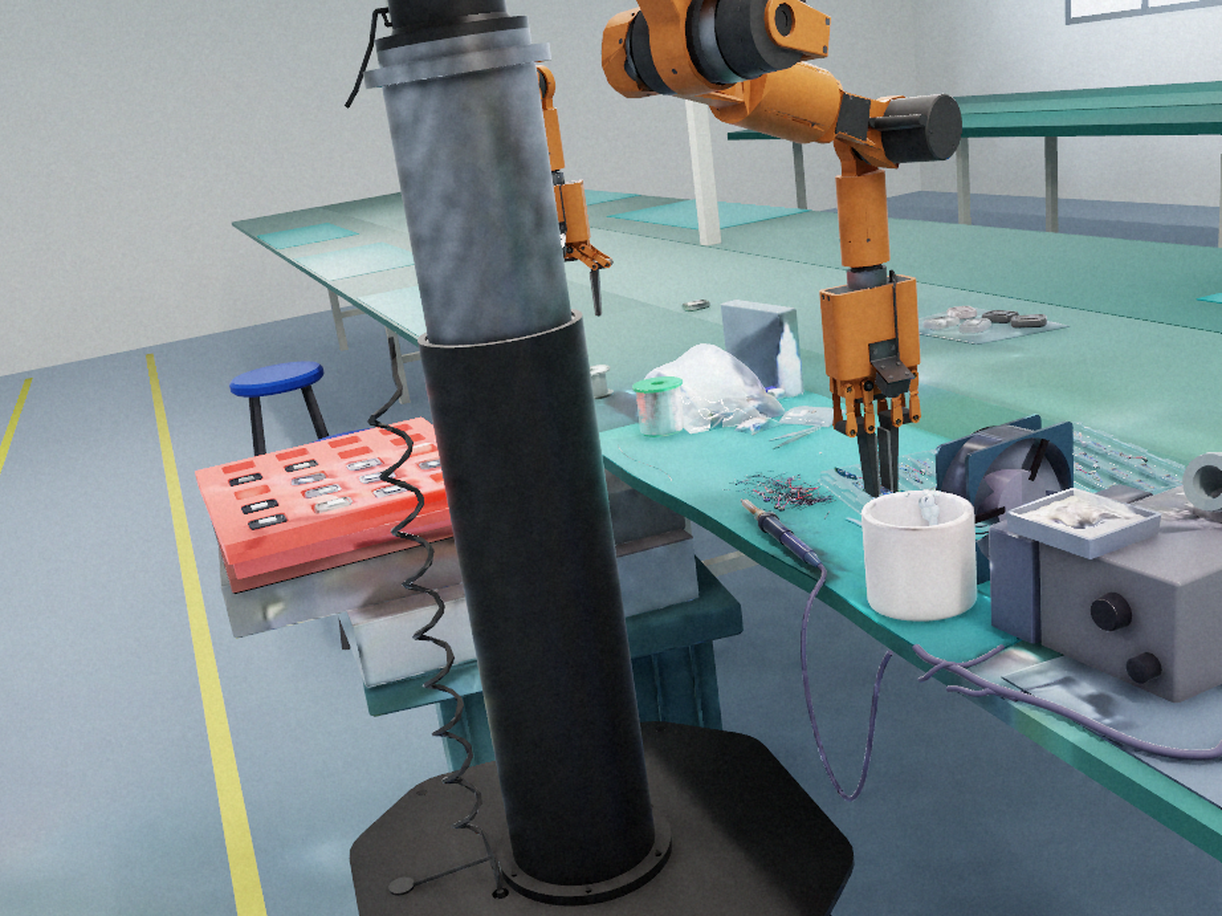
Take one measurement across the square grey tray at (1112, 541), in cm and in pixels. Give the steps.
Physical span ≈ 8.6 cm
Endpoints: (1020, 505), (1141, 540)
Span in the image = √((1141 - 1020)² + (540 - 505)²) = 126 px
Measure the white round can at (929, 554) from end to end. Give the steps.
Physical span ≈ 8.6 cm
Endpoints: (864, 559), (975, 552)
Span in the image = √((975 - 864)² + (559 - 552)²) = 111 px
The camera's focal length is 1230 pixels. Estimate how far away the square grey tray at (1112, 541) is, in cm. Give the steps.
Distance from the camera = focal length · physical span / span in the image = 1230 · 8.6 / 126 = 84.0 cm
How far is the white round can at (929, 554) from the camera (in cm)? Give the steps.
Distance from the camera = focal length · physical span / span in the image = 1230 · 8.6 / 111 = 95.3 cm
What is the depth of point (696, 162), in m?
3.015
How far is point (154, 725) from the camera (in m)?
2.700
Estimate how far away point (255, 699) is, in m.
2.749
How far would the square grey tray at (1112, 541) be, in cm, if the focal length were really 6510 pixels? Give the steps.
Distance from the camera = focal length · physical span / span in the image = 6510 · 8.6 / 126 = 444.3 cm
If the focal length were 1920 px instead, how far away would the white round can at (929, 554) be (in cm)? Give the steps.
Distance from the camera = focal length · physical span / span in the image = 1920 · 8.6 / 111 = 148.8 cm
